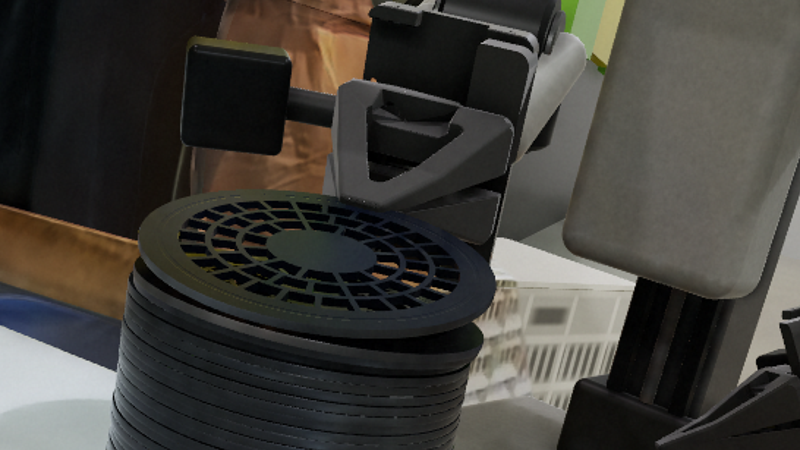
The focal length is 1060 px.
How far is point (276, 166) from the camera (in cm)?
113.7
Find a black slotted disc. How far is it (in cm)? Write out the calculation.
Location: (318, 249)
Edges: (139, 234), (495, 293)
Span in pixels = sqrt((495 - 139)^2 + (293 - 234)^2) = 361 px
Physical span ≈ 9.7 cm
Distance from the camera = focal length * physical span / span in pixels = 1060 * 9.7 / 361 = 28.5 cm
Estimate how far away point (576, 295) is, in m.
1.729
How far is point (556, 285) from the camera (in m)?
1.671
